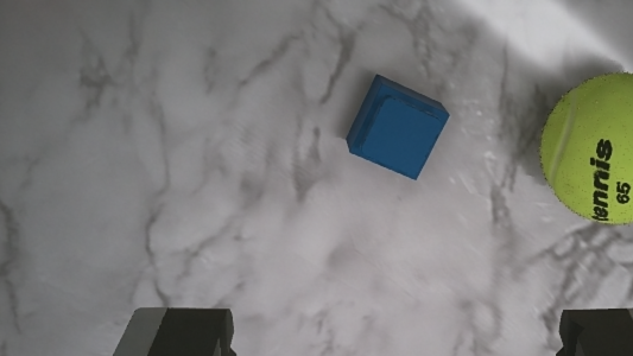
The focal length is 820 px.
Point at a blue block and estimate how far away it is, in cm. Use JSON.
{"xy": [386, 125], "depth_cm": 33.2}
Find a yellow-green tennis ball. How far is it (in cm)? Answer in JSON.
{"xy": [605, 166], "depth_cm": 31.4}
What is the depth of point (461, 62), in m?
0.349
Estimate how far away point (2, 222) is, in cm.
35.3
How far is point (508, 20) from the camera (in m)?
0.345
